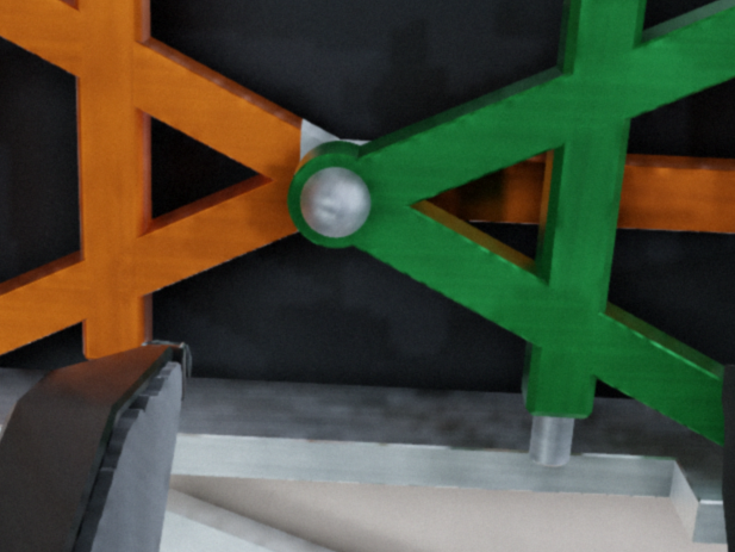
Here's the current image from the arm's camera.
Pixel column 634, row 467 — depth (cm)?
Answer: 15.7 cm.
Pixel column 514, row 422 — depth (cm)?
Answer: 16.5 cm.
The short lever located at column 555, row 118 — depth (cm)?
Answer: 13.2 cm.
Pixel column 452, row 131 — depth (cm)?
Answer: 13.3 cm.
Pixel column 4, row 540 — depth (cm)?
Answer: 7.1 cm.
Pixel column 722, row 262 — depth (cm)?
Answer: 17.0 cm.
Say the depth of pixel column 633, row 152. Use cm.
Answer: 16.5 cm.
